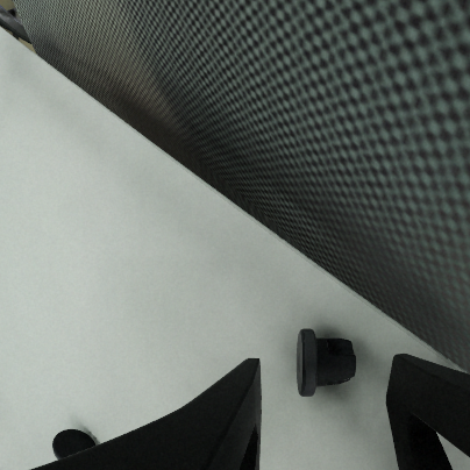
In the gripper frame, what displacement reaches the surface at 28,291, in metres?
Using the gripper's own axes, the move from the fingertips to the surface at 28,291 is 0.137 metres to the left, 0.011 metres down and 0.064 metres forward.
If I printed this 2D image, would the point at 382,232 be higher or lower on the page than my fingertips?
In the 2D image, the point at 382,232 appears higher than the fingertips.
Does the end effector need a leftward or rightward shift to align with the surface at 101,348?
Measured against the claw, the surface at 101,348 lies left.
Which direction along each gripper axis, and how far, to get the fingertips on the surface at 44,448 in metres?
In the tool frame, the surface at 44,448 is offset from the fingertips by 0.126 metres to the left, 0.081 metres down and 0.026 metres forward.
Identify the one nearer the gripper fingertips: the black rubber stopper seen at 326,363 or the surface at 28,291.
Between the surface at 28,291 and the black rubber stopper seen at 326,363, the end-of-arm tool is nearest to the black rubber stopper seen at 326,363.
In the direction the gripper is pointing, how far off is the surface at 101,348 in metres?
The approach-axis offset between the TCP and the surface at 101,348 is 0.042 metres.
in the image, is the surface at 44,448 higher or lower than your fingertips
In the image, the surface at 44,448 appears lower than the fingertips.
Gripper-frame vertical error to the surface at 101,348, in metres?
The gripper's vertical error to the surface at 101,348, expressed in its own frame, is 0.023 metres down.
